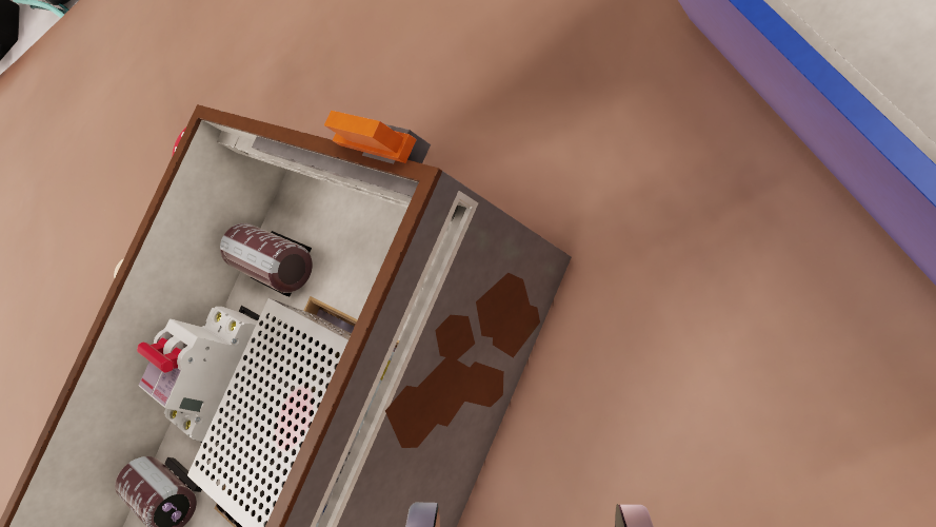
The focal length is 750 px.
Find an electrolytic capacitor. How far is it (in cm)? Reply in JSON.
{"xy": [282, 271], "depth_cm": 44.9}
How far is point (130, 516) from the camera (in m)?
0.492
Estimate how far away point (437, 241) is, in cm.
33.7
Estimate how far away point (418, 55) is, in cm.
55.2
